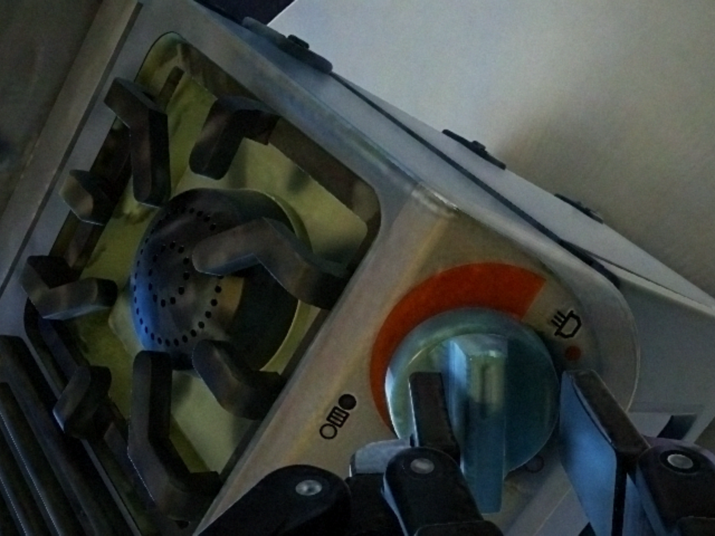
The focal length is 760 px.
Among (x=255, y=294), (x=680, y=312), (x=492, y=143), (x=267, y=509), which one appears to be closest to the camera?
(x=267, y=509)

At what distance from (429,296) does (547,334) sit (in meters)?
0.030

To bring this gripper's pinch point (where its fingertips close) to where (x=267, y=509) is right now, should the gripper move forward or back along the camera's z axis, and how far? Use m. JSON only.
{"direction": "back", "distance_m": 0.058}

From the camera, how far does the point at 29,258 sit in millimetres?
266

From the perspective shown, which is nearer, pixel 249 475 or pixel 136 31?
pixel 249 475

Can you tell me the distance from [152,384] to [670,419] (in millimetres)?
295

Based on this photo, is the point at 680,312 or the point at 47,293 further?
the point at 680,312

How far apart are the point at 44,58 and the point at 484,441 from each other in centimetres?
22.3

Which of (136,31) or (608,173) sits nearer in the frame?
(136,31)

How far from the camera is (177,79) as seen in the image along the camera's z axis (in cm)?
26.0

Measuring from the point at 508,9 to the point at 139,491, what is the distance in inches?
19.96

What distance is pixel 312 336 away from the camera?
200mm

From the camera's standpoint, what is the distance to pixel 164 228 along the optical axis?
241 mm

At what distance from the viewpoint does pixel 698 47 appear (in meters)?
0.513

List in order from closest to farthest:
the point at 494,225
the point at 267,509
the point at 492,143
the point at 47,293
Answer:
the point at 267,509 → the point at 494,225 → the point at 47,293 → the point at 492,143

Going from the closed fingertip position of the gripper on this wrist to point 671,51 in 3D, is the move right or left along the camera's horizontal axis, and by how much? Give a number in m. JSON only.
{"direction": "right", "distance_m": 0.185}

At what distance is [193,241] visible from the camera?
23.0 cm

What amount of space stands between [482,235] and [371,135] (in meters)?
0.046

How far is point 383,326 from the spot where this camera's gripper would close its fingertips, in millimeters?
33

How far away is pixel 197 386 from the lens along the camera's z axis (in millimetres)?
263

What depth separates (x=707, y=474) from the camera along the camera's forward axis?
11.8cm

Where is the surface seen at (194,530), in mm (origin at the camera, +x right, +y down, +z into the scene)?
(-46, 75, 217)

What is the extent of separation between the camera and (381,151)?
189 mm

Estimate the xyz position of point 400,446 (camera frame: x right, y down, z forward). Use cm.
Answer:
(0.8, 3.2, 13.9)

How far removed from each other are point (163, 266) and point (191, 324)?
2.2 centimetres

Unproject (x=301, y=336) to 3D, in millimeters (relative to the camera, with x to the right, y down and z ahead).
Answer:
(-18, 21, 236)

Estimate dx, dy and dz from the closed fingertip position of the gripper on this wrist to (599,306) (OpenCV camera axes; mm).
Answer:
(29, -23, 20)
